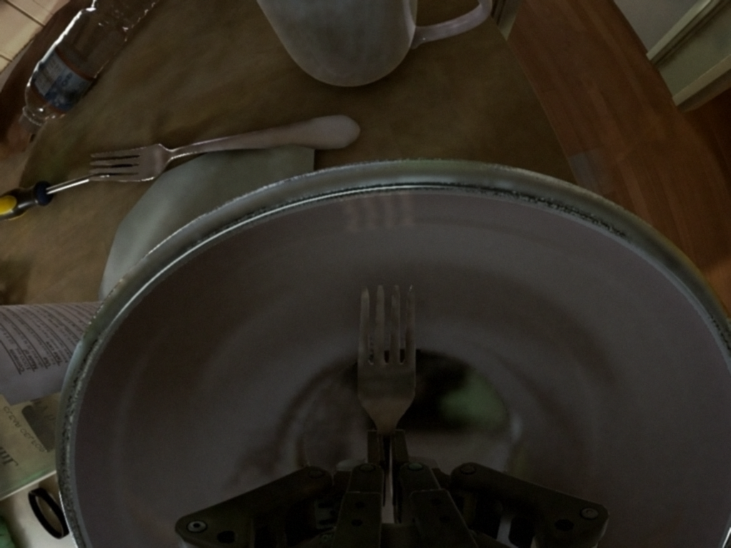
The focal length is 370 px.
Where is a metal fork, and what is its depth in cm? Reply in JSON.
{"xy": [375, 382], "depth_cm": 16.4}
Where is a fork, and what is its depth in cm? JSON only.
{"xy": [345, 134], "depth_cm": 21.4}
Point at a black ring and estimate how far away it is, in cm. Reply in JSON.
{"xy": [42, 493], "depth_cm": 23.7}
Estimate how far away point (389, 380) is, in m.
0.164
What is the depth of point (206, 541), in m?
0.073
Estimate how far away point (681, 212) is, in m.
1.018
